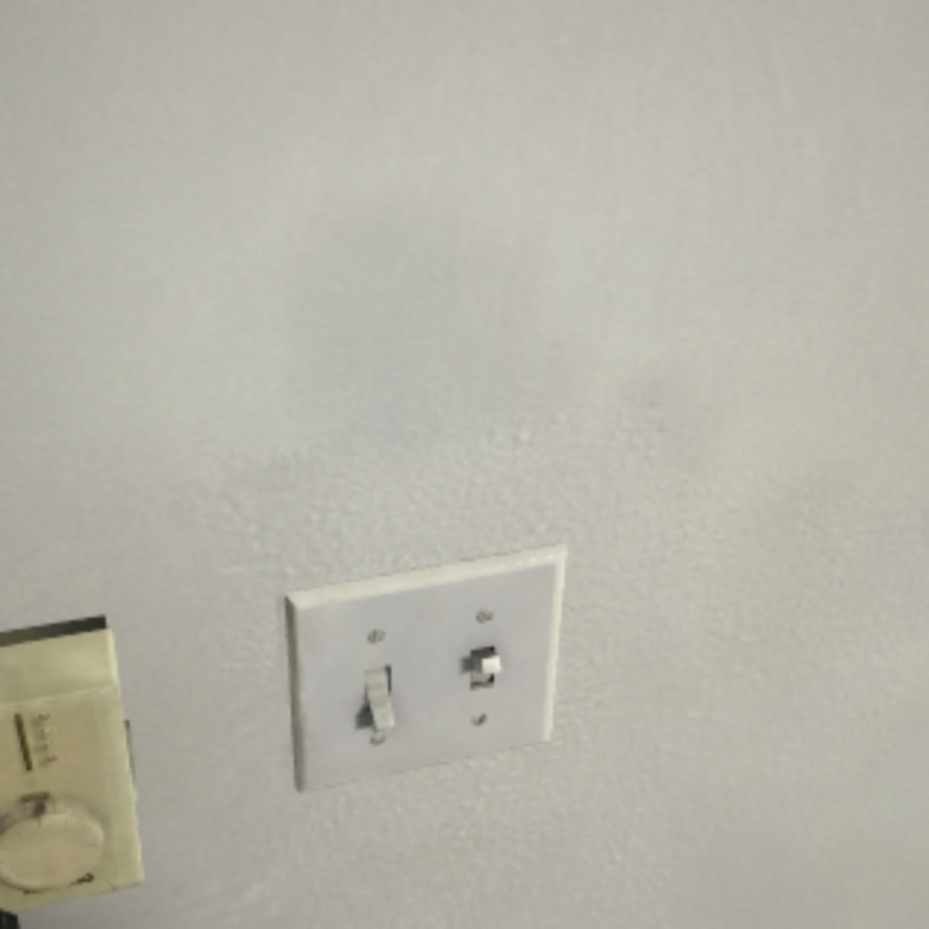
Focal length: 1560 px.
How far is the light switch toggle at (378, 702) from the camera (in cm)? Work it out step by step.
Physical span ~ 2.6 cm
Edges: (373, 667), (382, 731)
Span in pixels = sqrt((382 - 373)**2 + (731 - 667)**2) = 65 px
Distance = focal length * physical span / span in pixels = 1560 * 2.6 / 65 = 62.4 cm
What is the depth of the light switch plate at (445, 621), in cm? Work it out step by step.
Physical span ~ 11.4 cm
Edges: (291, 692), (558, 644)
Span in pixels = sqrt((558 - 291)**2 + (692 - 644)**2) = 271 px
Distance = focal length * physical span / span in pixels = 1560 * 11.4 / 271 = 65.6 cm
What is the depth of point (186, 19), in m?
0.46
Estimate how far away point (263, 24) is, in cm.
47.0
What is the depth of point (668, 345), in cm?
58.3
